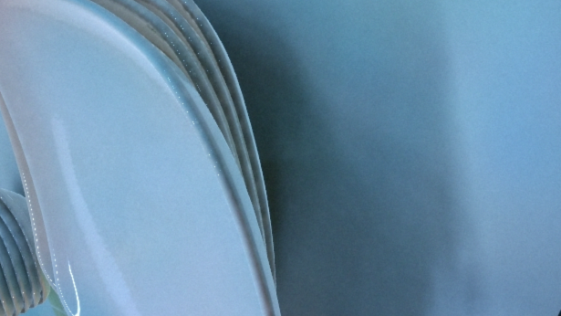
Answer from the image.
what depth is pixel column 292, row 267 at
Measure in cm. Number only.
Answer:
23.4
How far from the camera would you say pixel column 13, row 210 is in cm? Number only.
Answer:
43.6
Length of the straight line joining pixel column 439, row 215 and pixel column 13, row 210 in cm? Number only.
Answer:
39.4
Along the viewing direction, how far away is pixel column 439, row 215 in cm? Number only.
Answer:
16.8
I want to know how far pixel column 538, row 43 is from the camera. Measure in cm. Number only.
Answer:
12.8
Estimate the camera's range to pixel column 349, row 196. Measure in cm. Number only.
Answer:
19.3
